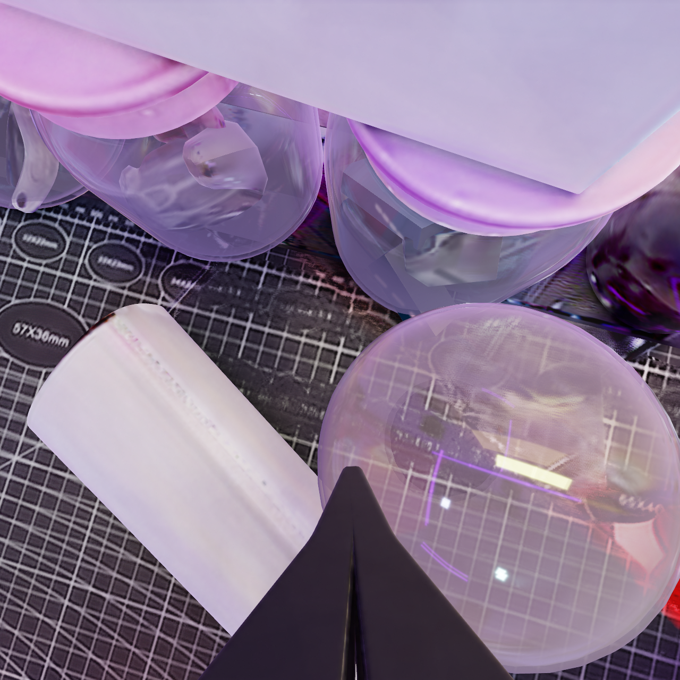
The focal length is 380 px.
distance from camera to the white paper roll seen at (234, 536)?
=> 14.3 centimetres or so.
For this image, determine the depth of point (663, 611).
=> Approximately 18.1 centimetres.
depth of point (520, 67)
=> Looks like 6.2 centimetres.
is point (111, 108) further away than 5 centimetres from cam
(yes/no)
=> yes
